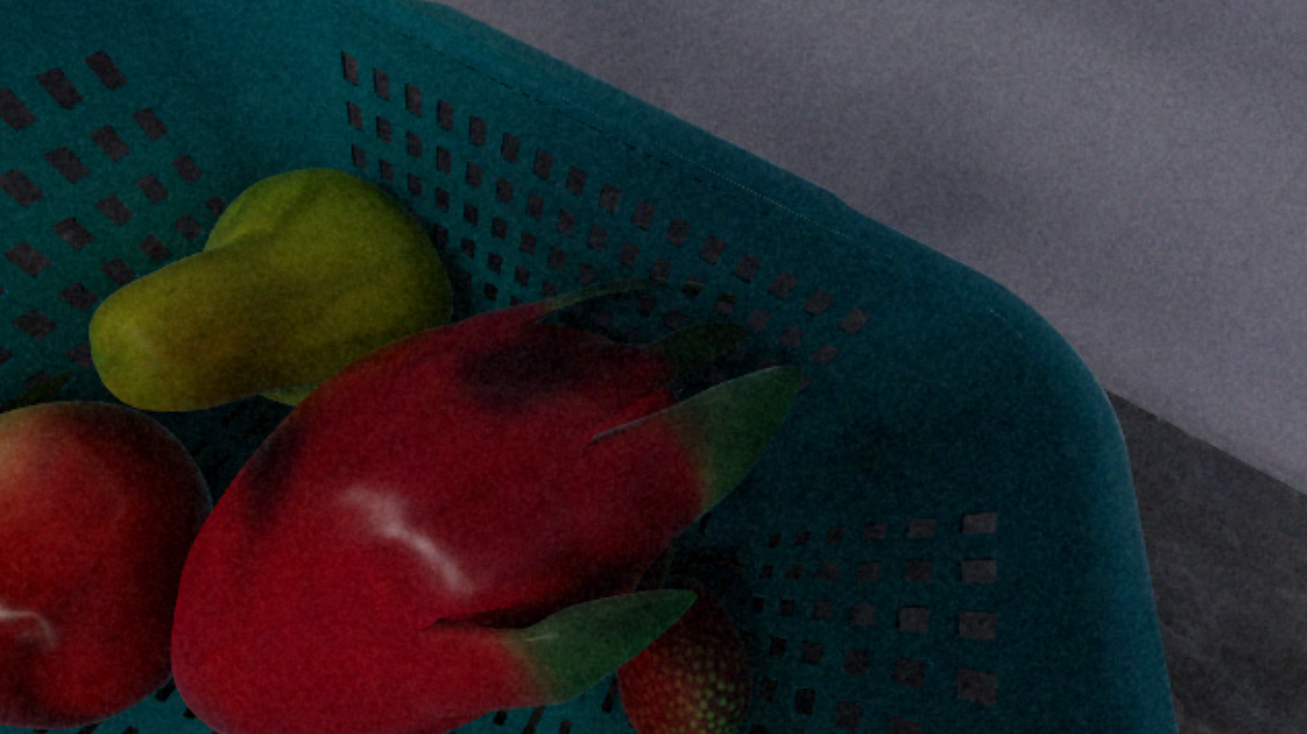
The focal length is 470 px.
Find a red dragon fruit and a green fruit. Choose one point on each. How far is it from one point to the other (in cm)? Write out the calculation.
Red dragon fruit: pixel (451, 588), depth ~ 8.1 cm
Green fruit: pixel (187, 340), depth ~ 10.1 cm
Gap across the image ~ 7.7 cm
Depth gap = 10.1 - 8.1 = 2.0 cm
Total distance = sqrt(gap across the image**2 + depth gap**2) = sqrt(7.7**2 + 2.0**2) = 8.0 cm
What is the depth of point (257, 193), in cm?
13.2
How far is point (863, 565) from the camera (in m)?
0.183
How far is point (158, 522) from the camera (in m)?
0.110
